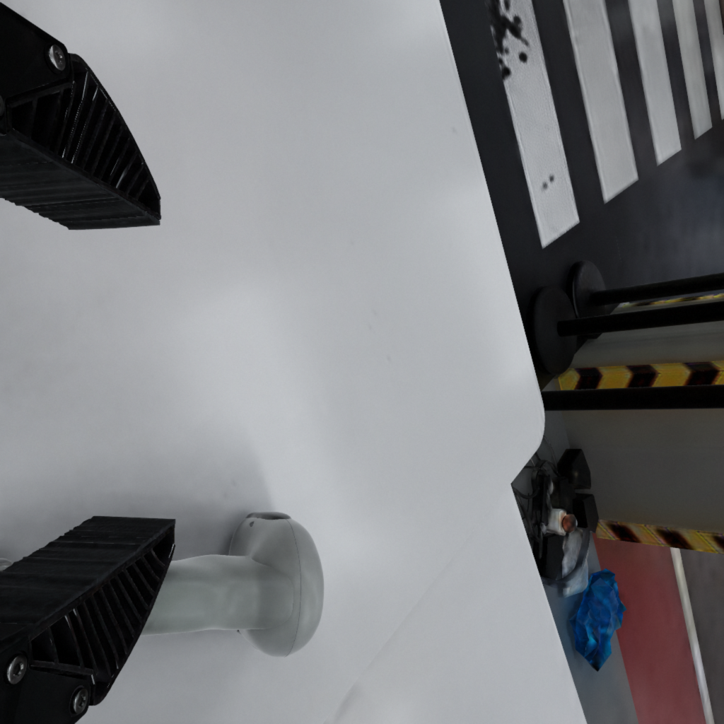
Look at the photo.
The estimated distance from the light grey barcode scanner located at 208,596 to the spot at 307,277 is 218 millimetres.
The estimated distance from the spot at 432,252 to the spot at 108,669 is 438 millimetres.
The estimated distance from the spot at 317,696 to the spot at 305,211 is 314 millimetres.
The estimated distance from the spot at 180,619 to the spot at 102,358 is 129 millimetres.
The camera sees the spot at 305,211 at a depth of 428 millimetres.
